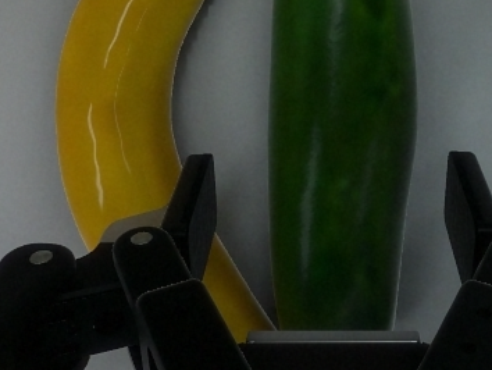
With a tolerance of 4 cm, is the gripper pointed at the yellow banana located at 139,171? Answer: No.
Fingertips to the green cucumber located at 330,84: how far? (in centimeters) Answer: ~2.7 cm.
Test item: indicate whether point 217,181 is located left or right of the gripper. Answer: Left.
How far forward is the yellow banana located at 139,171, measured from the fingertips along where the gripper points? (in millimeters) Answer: ~23 mm.
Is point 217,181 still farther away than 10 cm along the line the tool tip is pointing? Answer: No.
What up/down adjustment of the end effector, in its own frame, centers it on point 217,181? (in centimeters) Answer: Down: 3.1 cm.
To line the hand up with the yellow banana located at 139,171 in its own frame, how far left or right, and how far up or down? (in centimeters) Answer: Left: 5.9 cm, then down: 1.2 cm.
